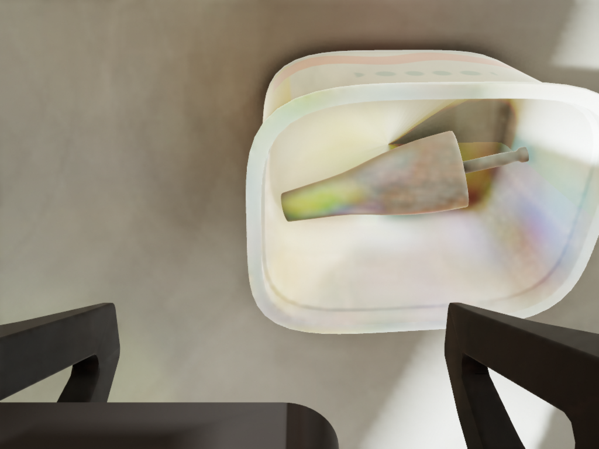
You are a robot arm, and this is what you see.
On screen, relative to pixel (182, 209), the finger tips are lower.
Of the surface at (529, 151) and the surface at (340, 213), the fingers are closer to the surface at (340, 213).
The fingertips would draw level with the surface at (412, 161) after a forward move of 8 cm.
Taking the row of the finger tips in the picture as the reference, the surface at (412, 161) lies above it.
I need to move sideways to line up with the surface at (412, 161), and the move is 5 cm to the right.
